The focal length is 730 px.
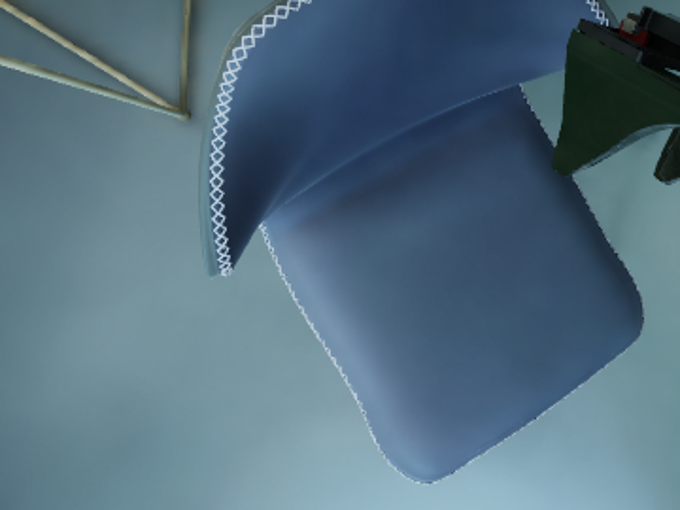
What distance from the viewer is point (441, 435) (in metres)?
0.928

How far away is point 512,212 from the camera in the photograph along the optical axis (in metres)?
0.944

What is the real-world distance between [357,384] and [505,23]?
0.472 meters

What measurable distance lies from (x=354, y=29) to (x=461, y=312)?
43.3 cm

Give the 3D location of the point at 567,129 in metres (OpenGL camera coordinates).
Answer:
(0.122, 0.067, -0.375)

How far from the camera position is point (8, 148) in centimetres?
154.9

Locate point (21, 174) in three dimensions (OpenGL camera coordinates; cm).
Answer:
(-54.5, 16.1, -154.9)

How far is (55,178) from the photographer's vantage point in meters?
1.538

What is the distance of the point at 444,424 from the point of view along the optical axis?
3.043 feet

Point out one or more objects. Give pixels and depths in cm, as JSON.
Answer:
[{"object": "upholstered chair", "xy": [439, 178], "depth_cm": 94.4}]

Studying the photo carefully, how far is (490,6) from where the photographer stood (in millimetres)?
669

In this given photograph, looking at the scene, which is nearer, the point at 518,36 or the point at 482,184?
the point at 518,36

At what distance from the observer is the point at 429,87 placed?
2.649ft

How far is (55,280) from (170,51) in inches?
18.26

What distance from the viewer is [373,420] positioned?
94.0 centimetres

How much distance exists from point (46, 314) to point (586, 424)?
3.330ft
